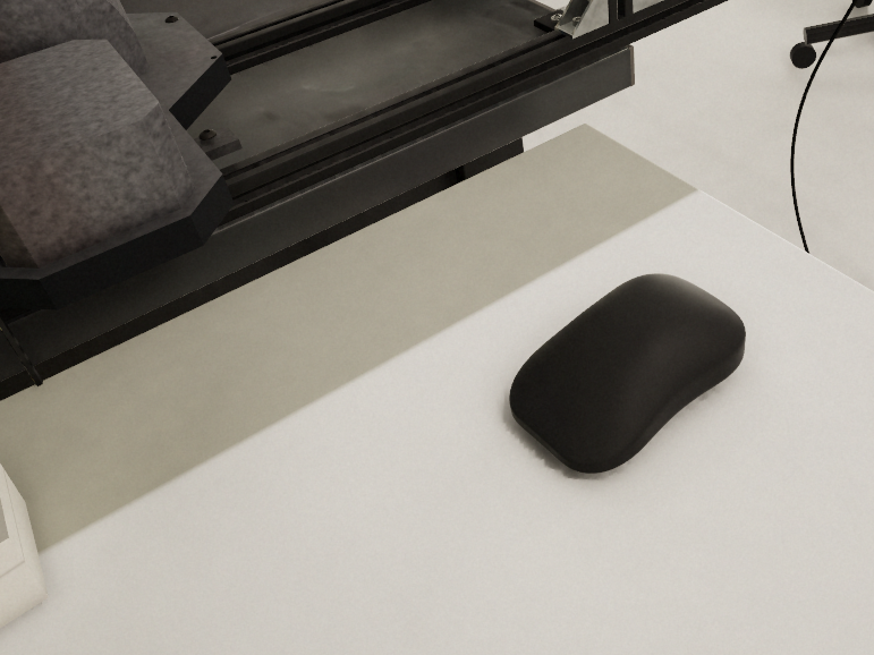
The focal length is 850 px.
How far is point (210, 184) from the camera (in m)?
0.393
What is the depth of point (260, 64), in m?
0.586
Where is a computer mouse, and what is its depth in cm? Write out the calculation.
Location: (604, 369)
Opposite edges: (538, 442), (712, 295)
Apparent size = sqrt((712 - 538)**2 + (442 - 295)**2) = 228 px
Physical size ~ 9.1 cm
Depth = focal length * physical size / apparent size = 850 * 9.1 / 228 = 33.9 cm
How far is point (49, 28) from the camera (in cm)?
42.9
